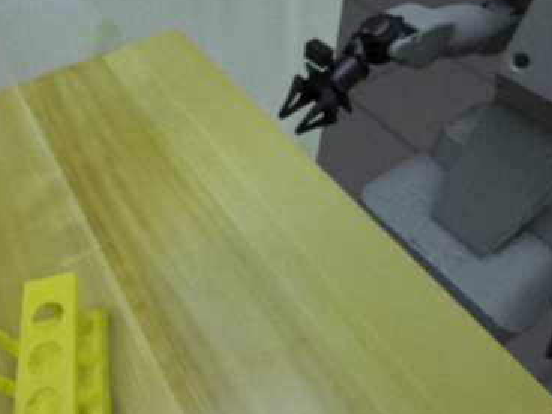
### How far is the point at (389,224) from the yellow test tube rack near (81,351)?
~34.2 in

### Identify whichever of the point at (56,185) and the point at (150,411) lies farther from the camera.
Probably the point at (56,185).

### Any idea how far the point at (204,359) is from the point at (56,185)?
Around 11.3 in.

### I'd like the distance from the camera to the point at (204,359).
It's roughly 14.4 in from the lens.

### Report the depth value at the yellow test tube rack near (81,351).
Roughly 13.9 in from the viewpoint.

### Next: the point at (282,342) or the point at (375,239), which is closer to the camera?
The point at (282,342) is nearer.

### Need depth of the point at (69,179) from the camera.
I'd estimate 19.1 in.

